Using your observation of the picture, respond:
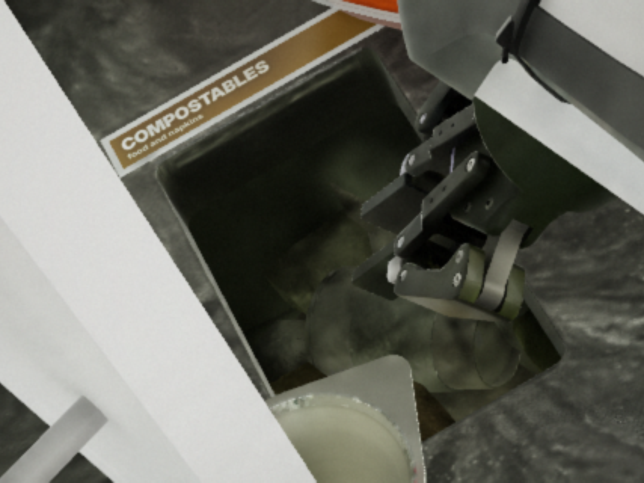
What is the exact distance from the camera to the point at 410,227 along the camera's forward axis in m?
0.83

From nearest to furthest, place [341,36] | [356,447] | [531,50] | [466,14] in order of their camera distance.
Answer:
[531,50] < [466,14] < [356,447] < [341,36]

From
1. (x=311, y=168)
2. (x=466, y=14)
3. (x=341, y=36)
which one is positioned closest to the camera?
(x=466, y=14)

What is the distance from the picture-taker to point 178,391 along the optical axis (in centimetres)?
36.6

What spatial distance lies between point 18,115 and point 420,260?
53.3 centimetres

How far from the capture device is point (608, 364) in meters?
1.03

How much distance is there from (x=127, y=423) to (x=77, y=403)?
23 mm

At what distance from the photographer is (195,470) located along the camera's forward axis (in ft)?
1.26

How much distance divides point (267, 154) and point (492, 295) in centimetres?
45.6

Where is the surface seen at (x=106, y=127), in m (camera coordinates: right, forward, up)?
(-0.126, 1.210, 0.067)

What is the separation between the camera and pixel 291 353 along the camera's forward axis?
4.595 feet

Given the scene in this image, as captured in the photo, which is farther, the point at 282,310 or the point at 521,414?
the point at 282,310

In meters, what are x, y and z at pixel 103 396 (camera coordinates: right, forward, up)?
(-0.042, 0.396, -0.030)

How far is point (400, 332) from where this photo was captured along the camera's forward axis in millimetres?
1332

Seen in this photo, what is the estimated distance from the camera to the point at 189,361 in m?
0.36

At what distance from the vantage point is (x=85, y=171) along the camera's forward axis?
1.049 ft

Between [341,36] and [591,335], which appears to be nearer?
[591,335]

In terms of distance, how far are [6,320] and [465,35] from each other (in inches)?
7.17

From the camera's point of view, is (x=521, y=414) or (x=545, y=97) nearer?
(x=545, y=97)

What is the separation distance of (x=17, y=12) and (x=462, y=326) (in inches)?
13.43

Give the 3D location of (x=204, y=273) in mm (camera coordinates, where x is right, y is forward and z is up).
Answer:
(-65, 1135, -18)

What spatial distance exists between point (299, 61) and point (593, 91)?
72.6cm

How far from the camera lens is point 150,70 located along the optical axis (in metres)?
1.22
